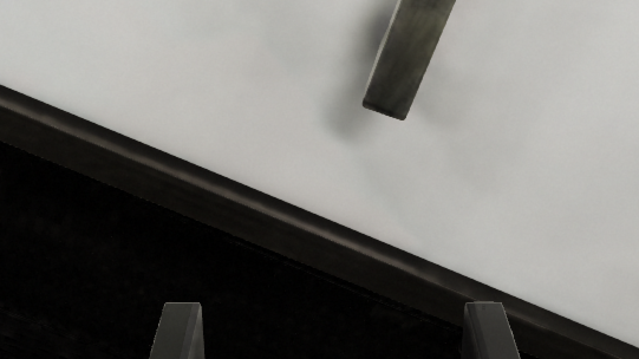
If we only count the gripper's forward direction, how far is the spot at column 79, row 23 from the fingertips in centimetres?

13.4 centimetres

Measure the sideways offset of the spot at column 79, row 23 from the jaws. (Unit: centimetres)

Left 7.6 centimetres

